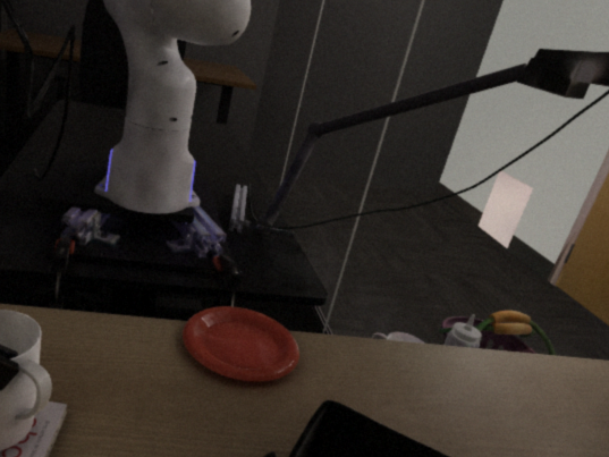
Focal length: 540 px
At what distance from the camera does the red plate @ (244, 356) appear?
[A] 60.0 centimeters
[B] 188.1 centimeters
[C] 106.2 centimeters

A

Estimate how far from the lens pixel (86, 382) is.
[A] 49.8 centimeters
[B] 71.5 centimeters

A

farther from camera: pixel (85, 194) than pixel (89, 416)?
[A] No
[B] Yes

B

